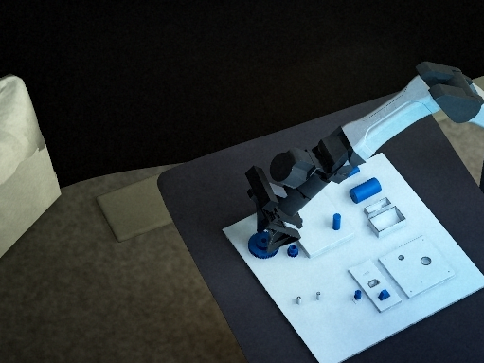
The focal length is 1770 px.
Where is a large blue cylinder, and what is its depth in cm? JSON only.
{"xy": [361, 189], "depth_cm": 357.5}
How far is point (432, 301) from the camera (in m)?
3.450
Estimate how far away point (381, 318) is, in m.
3.423
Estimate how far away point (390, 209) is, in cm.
356.3
